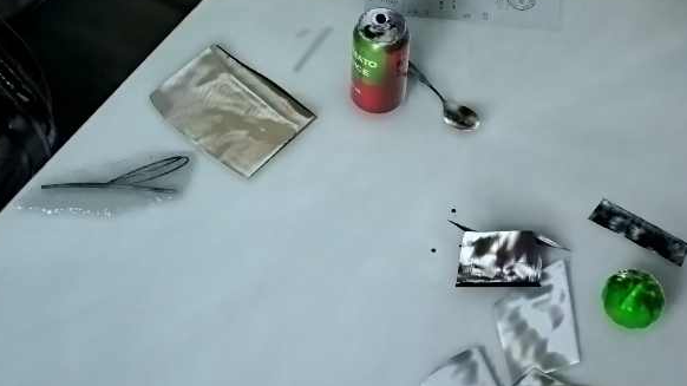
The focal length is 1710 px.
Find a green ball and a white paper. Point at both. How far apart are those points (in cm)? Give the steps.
Green ball: at (629, 289), depth ≈ 177.0 cm
White paper: at (529, 2), depth ≈ 213.4 cm
Offset in the image plane ≈ 29.3 cm
Depth offset = 213.4 - 177.0 = 36.4 cm
Total distance = sqrt(offset in the image plane^2 + depth offset^2) = sqrt(29.3^2 + 36.4^2) = 46.7 cm
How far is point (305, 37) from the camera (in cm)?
208.8
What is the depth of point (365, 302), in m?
1.816
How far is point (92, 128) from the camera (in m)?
1.980
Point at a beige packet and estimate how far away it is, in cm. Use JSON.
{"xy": [241, 98], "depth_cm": 200.1}
